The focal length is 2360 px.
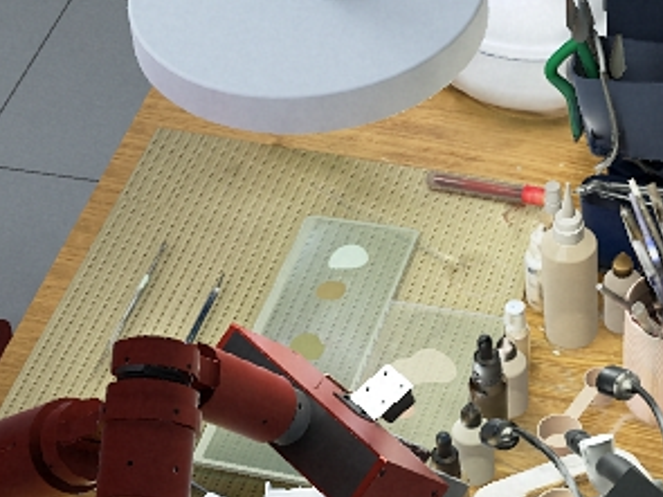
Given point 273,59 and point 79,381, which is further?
point 79,381

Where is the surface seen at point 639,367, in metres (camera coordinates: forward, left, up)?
(1.748, -0.228, -0.088)

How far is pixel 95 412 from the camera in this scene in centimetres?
138.0

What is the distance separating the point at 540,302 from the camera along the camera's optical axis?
6.142ft

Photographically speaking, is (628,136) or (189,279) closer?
(628,136)

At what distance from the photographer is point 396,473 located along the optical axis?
1.439 m

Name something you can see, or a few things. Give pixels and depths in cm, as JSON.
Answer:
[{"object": "tall beige squeeze bottle", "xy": [567, 304], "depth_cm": 181.1}]

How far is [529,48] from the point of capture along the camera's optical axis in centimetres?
197.1

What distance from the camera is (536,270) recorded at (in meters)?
1.850

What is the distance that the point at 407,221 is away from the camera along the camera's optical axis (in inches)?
77.47

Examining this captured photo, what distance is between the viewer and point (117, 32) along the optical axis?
11.354 feet

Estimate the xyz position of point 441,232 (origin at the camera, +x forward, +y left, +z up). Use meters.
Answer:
(1.954, -0.091, 0.013)

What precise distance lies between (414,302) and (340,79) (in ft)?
1.816

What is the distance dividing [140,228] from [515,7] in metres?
0.363

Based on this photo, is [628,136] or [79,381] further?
[79,381]

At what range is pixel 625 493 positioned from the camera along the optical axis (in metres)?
1.422

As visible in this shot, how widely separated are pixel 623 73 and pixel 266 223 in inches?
14.35

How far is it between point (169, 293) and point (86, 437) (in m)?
0.543
